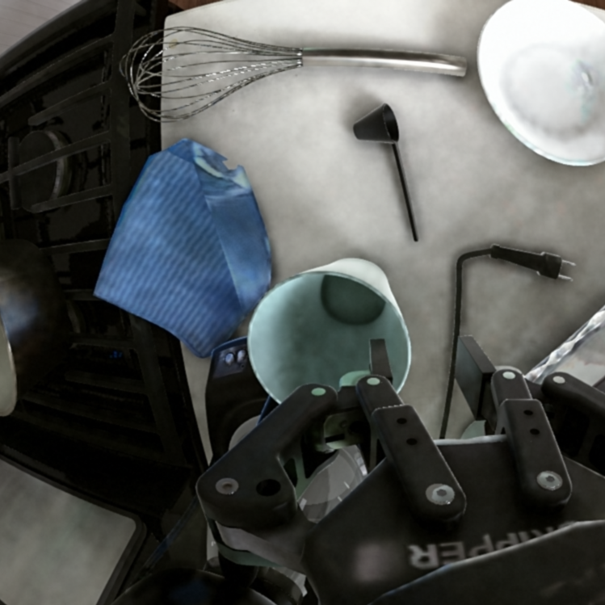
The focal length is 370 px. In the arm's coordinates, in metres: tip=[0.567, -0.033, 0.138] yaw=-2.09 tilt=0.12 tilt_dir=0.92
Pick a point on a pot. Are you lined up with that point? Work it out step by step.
Pot: pixel (21, 325)
Going straight down, the gripper lands at: (411, 283)
Gap right in the picture ≈ -0.337 m
Gap up in the picture ≈ -0.008 m
Picture right, in the arm's axes = (cos(yaw), sin(yaw)) = (cos(-2.09), sin(-2.09)) = (-0.496, -0.868)
Picture up, in the arm's axes = (-sin(yaw), cos(yaw)) = (0.868, -0.496)
Move = gap right × picture right + gap up × picture up = -0.337 × (-0.496, -0.868) + (-0.008) × (0.868, -0.496) = (0.160, 0.296) m
New position = tip + move = (0.567, -0.033) + (0.160, 0.296) = (0.727, 0.263) m
Distance to move = √(0.160² + 0.296²) = 0.336 m
Lined up (within 0.02 m)? 0.336 ≥ 0.02, so no
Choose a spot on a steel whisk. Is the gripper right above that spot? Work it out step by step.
Steel whisk: pixel (368, 60)
Going straight down, the gripper lands at: (411, 283)
Gap right in the picture ≈ -0.030 m
Gap up in the picture ≈ 0.177 m
Picture right, in the arm's axes = (cos(yaw), sin(yaw)) = (cos(-2.09), sin(-2.09)) = (-0.496, -0.868)
Picture up, in the arm's axes = (-sin(yaw), cos(yaw)) = (0.868, -0.496)
Move = gap right × picture right + gap up × picture up = -0.030 × (-0.496, -0.868) + 0.177 × (0.868, -0.496) = (0.169, -0.062) m
New position = tip + move = (0.567, -0.033) + (0.169, -0.062) = (0.736, -0.095) m
Distance to move = √(0.169² + (-0.062)²) = 0.180 m
Lined up (within 0.02 m)? 0.180 ≥ 0.02, so no
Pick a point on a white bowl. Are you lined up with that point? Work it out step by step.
White bowl: pixel (554, 90)
Going straight down, the gripper lands at: (411, 283)
Gap right in the picture ≈ 0.121 m
Gap up in the picture ≈ 0.166 m
Picture right, in the arm's axes = (cos(yaw), sin(yaw)) = (cos(-2.09), sin(-2.09)) = (-0.496, -0.868)
Picture up, in the arm's axes = (-sin(yaw), cos(yaw)) = (0.868, -0.496)
Move = gap right × picture right + gap up × picture up = 0.121 × (-0.496, -0.868) + 0.166 × (0.868, -0.496) = (0.084, -0.187) m
New position = tip + move = (0.567, -0.033) + (0.084, -0.187) = (0.651, -0.220) m
Distance to move = √(0.084² + (-0.187)²) = 0.205 m
Lined up (within 0.02 m)? 0.205 ≥ 0.02, so no
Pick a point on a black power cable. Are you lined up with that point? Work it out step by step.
Black power cable: pixel (546, 266)
Going straight down, the gripper lands at: (411, 283)
Gap right in the picture ≈ 0.110 m
Gap up in the picture ≈ 0.020 m
Picture right, in the arm's axes = (cos(yaw), sin(yaw)) = (cos(-2.09), sin(-2.09)) = (-0.496, -0.868)
Picture up, in the arm's axes = (-sin(yaw), cos(yaw)) = (0.868, -0.496)
Move = gap right × picture right + gap up × picture up = 0.110 × (-0.496, -0.868) + 0.020 × (0.868, -0.496) = (-0.037, -0.105) m
New position = tip + move = (0.567, -0.033) + (-0.037, -0.105) = (0.530, -0.138) m
Distance to move = √((-0.037)² + (-0.105)²) = 0.111 m
Lined up (within 0.02 m)? 0.111 ≥ 0.02, so no
